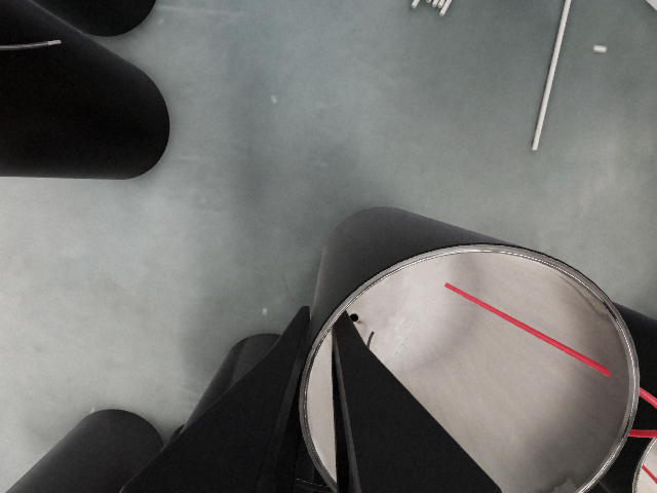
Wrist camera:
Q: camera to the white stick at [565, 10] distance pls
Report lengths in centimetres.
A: Approx. 23 centimetres.
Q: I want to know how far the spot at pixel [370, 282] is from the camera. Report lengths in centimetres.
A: Approx. 8 centimetres.
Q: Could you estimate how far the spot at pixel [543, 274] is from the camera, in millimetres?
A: Approx. 94 millimetres.
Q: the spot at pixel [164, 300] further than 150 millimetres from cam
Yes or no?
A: Yes.
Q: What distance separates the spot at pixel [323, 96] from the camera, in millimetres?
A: Approx. 244 millimetres.
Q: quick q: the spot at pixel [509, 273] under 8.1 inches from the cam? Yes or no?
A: Yes.
